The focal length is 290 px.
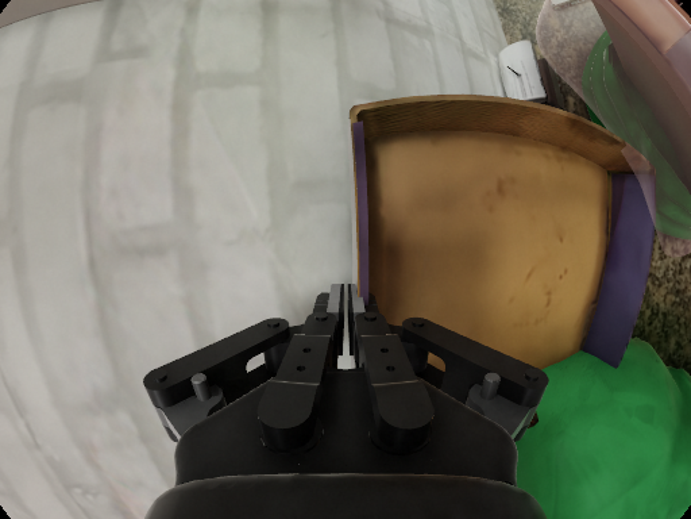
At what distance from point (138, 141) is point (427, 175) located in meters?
0.18

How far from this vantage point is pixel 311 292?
0.19 meters

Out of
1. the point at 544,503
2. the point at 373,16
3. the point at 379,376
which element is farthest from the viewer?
the point at 373,16

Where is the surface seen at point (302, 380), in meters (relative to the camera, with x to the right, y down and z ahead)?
(-0.011, 0.031, 0.070)

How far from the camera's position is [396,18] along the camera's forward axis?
0.21 m

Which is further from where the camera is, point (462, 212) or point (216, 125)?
point (462, 212)

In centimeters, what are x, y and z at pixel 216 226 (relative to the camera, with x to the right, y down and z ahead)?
(-7.5, -1.9, 15.8)

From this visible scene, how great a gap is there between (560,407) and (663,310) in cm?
23.0

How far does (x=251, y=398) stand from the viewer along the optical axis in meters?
0.07

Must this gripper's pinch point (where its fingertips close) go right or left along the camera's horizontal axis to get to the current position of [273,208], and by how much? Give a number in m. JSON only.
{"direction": "left", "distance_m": 0.045}

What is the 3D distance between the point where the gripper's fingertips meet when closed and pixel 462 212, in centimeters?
9.8

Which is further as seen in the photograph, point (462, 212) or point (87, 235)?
point (462, 212)

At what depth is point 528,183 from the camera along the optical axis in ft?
0.58

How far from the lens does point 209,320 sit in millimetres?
160

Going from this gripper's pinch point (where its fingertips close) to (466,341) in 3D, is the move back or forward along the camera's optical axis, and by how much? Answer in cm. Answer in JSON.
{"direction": "back", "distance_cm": 5.8}

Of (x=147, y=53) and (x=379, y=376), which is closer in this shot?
(x=379, y=376)

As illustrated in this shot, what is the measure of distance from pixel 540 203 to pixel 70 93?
0.33 metres

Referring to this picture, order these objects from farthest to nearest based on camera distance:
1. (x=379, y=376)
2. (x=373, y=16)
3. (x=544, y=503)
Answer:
(x=373, y=16) > (x=544, y=503) > (x=379, y=376)

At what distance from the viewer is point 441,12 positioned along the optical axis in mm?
243

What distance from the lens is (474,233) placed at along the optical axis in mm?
183

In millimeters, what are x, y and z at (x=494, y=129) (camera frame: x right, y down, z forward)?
(98, -86, 162)

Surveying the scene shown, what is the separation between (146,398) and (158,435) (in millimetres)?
31

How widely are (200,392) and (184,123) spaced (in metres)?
0.15

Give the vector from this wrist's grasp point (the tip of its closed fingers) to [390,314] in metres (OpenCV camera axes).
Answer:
(0.030, 0.012, 0.039)

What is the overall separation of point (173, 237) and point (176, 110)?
76mm

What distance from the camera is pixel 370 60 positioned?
200 mm

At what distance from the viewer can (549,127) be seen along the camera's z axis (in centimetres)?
14.5
